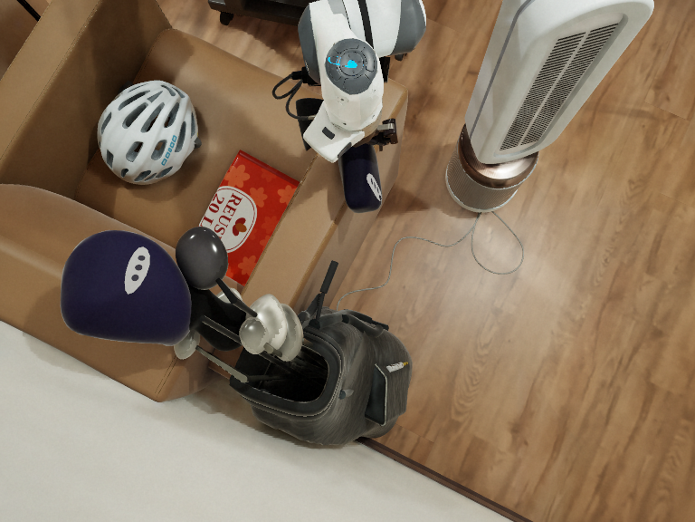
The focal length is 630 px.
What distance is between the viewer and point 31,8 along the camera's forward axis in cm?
188.9

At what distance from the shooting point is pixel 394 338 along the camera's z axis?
1622mm

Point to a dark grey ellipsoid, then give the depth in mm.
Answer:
(210, 263), 906 mm

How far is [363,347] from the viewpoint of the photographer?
1.345 metres

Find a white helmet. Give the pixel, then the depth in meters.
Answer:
(143, 96), 1.385 meters

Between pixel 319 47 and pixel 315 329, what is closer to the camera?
pixel 319 47

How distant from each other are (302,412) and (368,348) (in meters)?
0.338

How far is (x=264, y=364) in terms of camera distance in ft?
3.790

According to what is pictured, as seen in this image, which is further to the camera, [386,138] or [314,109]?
[314,109]

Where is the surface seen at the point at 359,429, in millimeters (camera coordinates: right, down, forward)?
(29, 392, 1465)

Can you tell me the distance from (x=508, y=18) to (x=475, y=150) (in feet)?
1.635

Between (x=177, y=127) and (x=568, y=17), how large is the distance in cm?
84.8

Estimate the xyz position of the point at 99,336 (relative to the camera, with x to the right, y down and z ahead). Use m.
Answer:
(-0.337, 0.103, 0.853)

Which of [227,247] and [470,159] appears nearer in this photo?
[227,247]

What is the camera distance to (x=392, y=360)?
155.3cm

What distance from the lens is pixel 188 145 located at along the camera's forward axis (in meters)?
1.430

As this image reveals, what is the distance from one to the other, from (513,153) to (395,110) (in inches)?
17.86

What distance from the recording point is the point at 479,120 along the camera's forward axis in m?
1.397

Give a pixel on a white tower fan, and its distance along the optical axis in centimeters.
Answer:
[526,55], 101.6 centimeters

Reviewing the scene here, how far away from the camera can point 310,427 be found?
3.879 feet
